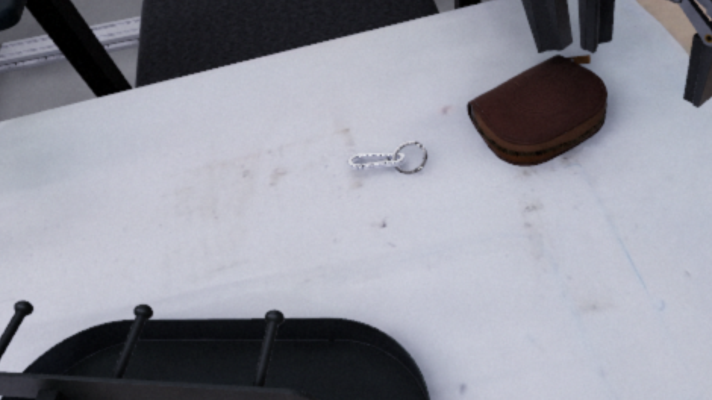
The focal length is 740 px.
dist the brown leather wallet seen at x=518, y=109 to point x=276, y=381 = 29cm.
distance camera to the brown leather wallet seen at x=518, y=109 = 61cm.
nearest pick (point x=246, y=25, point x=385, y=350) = Point x=385, y=350.
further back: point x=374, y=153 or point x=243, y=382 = Point x=374, y=153.
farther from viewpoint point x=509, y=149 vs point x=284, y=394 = Point x=509, y=149.
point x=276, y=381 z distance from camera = 52cm.
